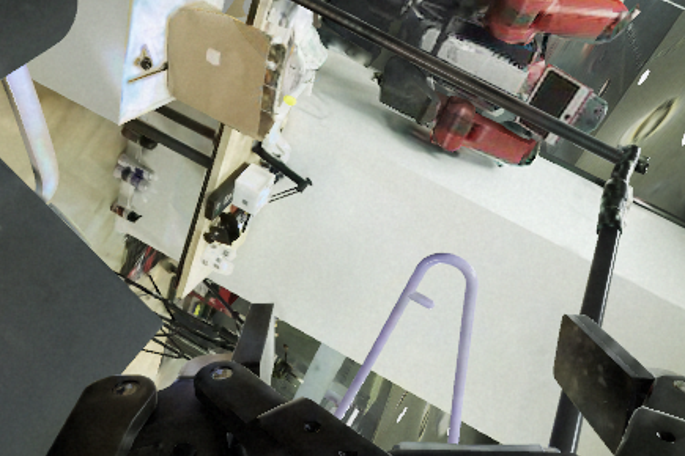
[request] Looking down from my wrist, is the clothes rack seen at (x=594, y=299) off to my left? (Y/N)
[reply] N
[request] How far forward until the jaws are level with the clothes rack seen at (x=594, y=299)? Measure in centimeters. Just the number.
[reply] 32.1
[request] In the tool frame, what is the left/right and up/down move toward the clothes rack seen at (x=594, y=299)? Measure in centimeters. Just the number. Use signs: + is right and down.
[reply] (23.9, 13.7)
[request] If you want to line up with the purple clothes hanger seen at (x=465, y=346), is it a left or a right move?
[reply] right
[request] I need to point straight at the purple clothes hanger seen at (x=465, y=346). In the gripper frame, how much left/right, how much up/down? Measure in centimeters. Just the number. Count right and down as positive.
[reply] (5.9, 8.6)
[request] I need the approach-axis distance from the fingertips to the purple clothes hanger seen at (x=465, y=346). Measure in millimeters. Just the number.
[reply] 138
